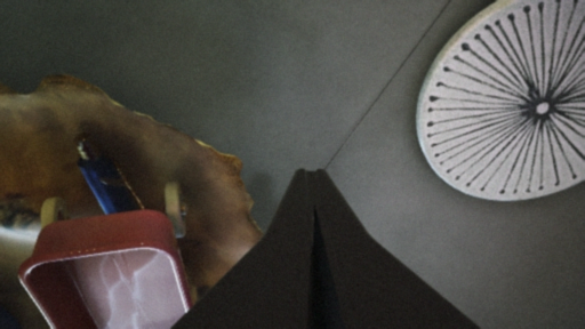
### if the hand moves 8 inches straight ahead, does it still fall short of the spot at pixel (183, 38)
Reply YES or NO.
NO.

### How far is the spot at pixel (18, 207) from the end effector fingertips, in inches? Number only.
5.6

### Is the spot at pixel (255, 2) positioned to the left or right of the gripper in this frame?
left

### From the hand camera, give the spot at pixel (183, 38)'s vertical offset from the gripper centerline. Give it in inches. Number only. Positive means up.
0.7

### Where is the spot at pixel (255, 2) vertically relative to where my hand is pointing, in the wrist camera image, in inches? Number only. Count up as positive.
1.2

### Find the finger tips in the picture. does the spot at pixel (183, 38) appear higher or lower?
Higher.

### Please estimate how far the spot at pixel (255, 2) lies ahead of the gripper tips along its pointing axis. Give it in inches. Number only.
4.5

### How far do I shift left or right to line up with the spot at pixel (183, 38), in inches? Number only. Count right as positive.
-1.8

